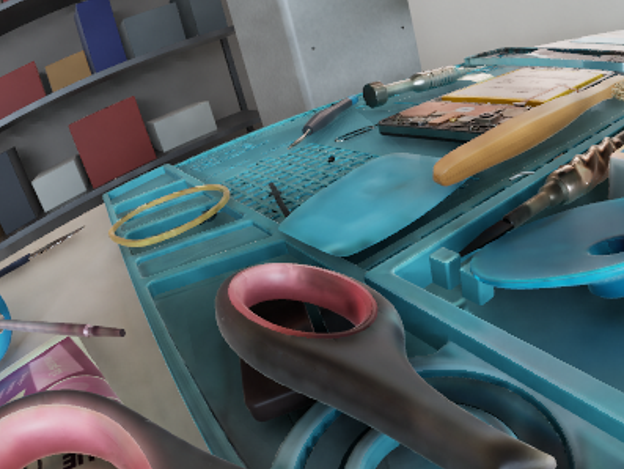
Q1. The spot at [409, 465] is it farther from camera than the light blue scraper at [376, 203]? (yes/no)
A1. no

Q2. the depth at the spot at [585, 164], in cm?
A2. The spot at [585, 164] sits about 10.5 cm away.

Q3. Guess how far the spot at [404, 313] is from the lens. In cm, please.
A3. I'd say 8.2 cm.

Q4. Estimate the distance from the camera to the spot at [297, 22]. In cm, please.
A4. Close to 44.0 cm.

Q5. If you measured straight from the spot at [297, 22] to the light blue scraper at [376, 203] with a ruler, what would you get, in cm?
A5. The distance is about 38.7 cm.

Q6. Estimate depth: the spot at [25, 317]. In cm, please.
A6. Its depth is about 15.3 cm.

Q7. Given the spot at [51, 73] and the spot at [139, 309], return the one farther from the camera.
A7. I think the spot at [51, 73].

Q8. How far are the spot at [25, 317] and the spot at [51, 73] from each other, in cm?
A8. Just about 169.4 cm.

